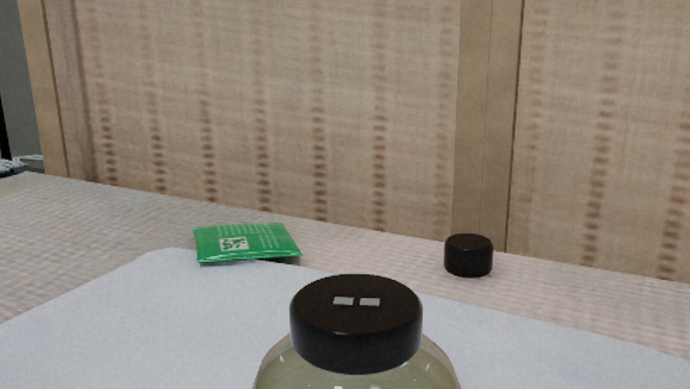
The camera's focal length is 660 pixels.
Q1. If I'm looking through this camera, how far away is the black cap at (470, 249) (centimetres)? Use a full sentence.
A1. The camera sees the black cap at (470, 249) at a depth of 47.7 cm.

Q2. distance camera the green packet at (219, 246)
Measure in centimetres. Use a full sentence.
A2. The camera's distance to the green packet at (219, 246) comes out to 50.8 cm.

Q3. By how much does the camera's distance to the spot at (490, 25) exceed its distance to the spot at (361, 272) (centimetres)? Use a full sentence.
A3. The depth gap between the spot at (361, 272) and the farther spot at (490, 25) is 14.3 cm.

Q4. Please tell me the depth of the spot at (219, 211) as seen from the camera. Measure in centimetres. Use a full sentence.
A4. The depth of the spot at (219, 211) is 62.7 cm.

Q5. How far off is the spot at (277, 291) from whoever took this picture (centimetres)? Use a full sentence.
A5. The z-distance from the camera to the spot at (277, 291) is 45.4 cm.

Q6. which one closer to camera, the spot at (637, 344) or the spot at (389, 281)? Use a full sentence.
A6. Looking at the spot at (637, 344) and the spot at (389, 281), the camera sits closer to the spot at (389, 281).

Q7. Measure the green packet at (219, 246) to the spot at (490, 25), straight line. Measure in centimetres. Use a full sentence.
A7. Between the green packet at (219, 246) and the spot at (490, 25), the distance is 33.9 cm.

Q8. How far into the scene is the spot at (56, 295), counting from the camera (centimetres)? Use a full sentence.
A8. The image puts the spot at (56, 295) at a depth of 46.2 cm.

